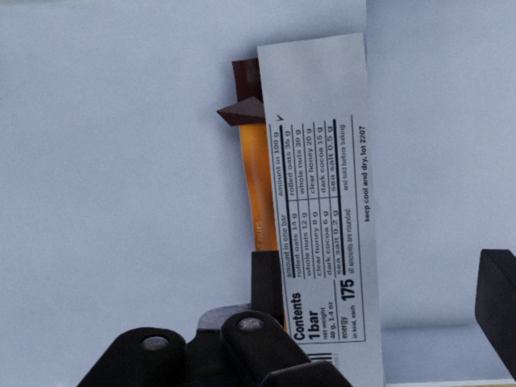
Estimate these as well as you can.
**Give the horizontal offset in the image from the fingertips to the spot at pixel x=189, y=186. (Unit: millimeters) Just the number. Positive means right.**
-56

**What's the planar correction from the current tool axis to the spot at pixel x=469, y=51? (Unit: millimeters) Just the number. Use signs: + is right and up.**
(51, 54)

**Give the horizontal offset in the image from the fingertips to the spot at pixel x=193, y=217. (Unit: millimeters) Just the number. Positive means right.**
-55

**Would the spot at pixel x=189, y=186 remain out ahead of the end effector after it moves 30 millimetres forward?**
yes

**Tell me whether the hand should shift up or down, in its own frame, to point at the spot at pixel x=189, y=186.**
up

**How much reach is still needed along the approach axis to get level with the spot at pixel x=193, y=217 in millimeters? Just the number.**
47

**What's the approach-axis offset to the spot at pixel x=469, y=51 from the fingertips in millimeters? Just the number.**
89

